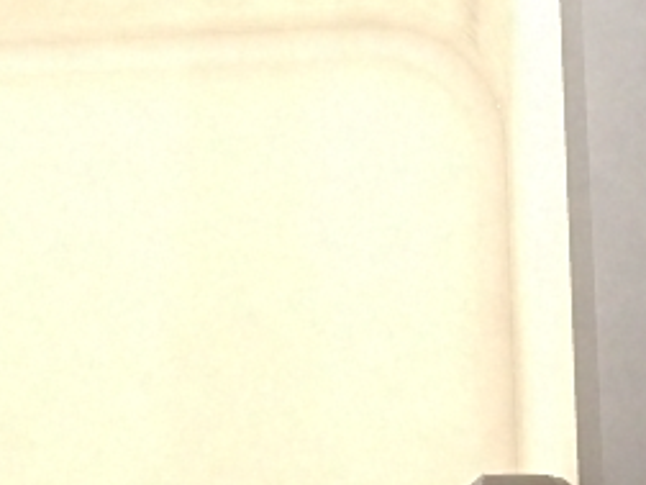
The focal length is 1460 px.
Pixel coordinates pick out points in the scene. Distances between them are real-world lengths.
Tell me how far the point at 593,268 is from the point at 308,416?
21.3 centimetres

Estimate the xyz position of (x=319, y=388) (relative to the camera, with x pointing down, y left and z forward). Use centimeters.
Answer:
(2.9, 0.1, 29.0)

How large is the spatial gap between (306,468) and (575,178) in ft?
0.683

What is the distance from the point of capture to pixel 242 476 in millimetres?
286

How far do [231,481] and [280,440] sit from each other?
0.041ft

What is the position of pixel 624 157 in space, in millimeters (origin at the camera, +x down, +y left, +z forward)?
(-5, -17, 82)

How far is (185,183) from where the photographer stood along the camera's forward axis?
0.312 metres

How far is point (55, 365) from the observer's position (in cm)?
30.1

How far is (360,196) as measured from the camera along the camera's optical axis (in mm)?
305

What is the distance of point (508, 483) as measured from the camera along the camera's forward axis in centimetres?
9.1

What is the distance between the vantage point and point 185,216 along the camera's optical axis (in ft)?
1.015

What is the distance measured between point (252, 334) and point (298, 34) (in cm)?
6.8

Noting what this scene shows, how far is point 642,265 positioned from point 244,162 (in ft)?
0.775

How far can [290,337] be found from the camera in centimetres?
29.5

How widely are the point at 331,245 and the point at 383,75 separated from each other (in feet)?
0.131

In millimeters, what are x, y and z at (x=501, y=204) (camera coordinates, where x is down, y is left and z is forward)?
(-8, -36, 297)

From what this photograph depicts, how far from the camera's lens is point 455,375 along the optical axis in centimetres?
28.7

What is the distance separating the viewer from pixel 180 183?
312 mm
